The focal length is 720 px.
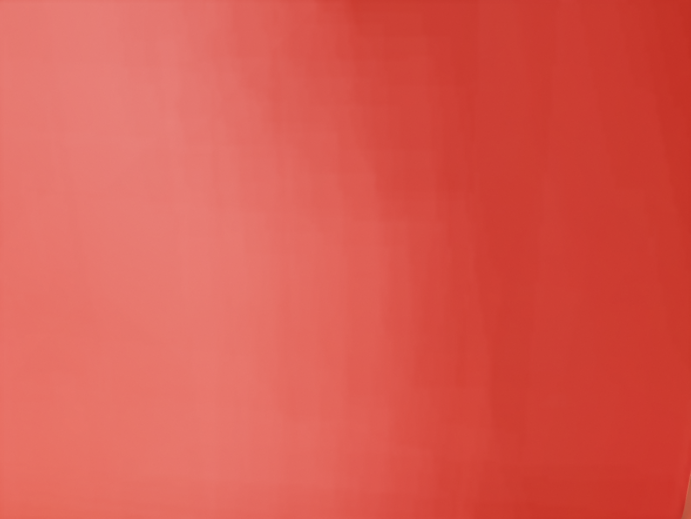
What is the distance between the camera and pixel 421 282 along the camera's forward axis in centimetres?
5.0

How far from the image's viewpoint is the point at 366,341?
0.052 meters

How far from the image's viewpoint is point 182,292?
53mm

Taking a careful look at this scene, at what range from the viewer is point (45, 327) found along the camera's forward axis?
0.182 feet

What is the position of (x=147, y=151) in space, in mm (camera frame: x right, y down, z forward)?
(-14, -7, 49)

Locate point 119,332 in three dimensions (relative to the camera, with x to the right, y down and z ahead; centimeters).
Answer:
(-1.7, 0.6, 5.5)

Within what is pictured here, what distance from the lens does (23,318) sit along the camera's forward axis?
0.055 metres

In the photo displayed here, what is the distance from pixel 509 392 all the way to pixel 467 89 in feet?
0.071

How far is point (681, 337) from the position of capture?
0.049m

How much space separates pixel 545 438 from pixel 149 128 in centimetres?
3.6

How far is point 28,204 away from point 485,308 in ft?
0.110

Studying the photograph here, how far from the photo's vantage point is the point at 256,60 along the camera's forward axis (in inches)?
1.81

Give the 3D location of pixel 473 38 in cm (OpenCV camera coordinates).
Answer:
(0.8, -1.3, 4.4)

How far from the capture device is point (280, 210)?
49 mm

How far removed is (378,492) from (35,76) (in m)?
0.039

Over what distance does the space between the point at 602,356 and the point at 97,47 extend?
4.0 cm

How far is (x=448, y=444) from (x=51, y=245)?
0.108 feet

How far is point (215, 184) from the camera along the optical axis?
0.162 feet
